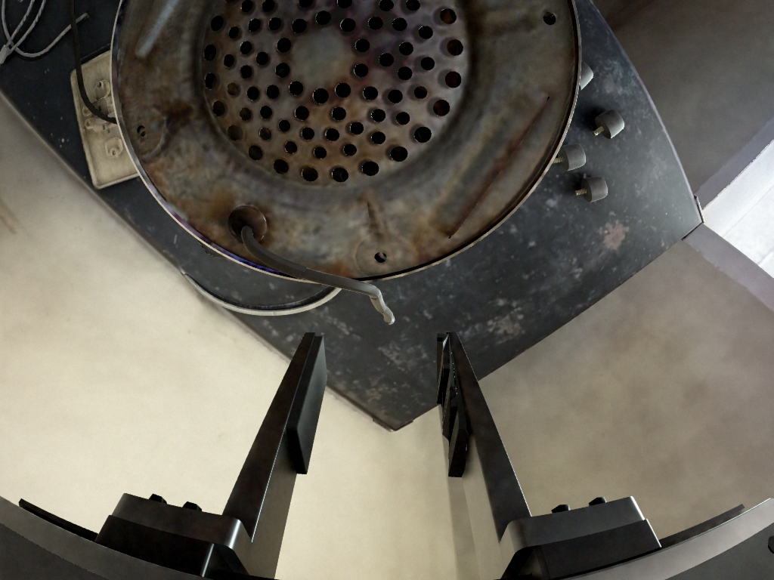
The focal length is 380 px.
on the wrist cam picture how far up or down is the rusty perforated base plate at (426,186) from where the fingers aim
57 millimetres up.
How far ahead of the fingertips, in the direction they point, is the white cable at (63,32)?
160 millimetres.
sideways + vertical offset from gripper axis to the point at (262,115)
51 millimetres left and 87 millimetres up.
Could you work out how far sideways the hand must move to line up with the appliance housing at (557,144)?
65 millimetres right.
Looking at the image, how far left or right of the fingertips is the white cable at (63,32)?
294 millimetres left.
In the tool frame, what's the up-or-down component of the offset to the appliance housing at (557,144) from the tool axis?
77 millimetres up.
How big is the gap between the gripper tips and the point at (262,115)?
112 millimetres.
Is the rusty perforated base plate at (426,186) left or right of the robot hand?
Right.
